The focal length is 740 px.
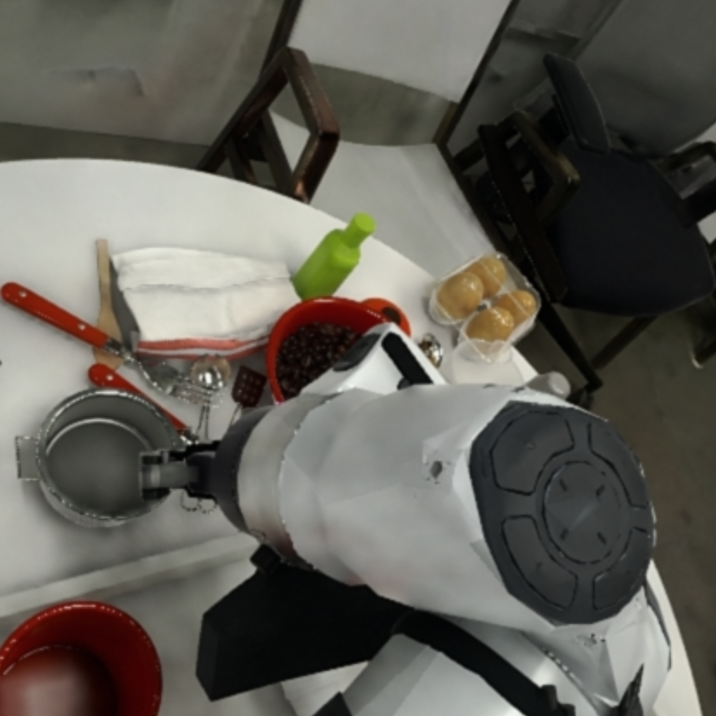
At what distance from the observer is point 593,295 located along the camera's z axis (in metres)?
1.490

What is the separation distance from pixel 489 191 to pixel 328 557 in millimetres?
1340

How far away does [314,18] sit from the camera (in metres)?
1.304

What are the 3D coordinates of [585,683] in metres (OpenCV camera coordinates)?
(0.083, 0.118, 0.273)

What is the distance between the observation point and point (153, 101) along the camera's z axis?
4.966 feet

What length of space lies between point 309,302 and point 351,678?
1.000 feet

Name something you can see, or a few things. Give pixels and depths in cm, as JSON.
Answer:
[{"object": "low steel pot", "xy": [84, 479], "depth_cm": 53.5}, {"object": "dish towel", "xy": [169, 318], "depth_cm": 60.1}, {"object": "green bottle", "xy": [314, 279], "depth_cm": 68.2}, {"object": "red bowl", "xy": [295, 319], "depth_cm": 64.4}]

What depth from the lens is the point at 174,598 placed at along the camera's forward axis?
522 millimetres

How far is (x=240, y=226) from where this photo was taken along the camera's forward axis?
0.733 m

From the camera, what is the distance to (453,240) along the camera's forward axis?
143.3 cm

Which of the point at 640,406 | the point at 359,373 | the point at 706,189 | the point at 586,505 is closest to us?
the point at 586,505

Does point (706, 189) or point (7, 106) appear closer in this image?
point (7, 106)

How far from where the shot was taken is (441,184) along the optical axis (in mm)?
1527

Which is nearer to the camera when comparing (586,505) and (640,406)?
(586,505)

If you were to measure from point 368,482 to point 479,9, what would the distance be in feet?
4.511

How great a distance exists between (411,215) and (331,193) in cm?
17.7

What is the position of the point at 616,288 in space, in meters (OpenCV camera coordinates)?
(0.530, -0.143, 1.527)

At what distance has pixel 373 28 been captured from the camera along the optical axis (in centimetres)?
137.6
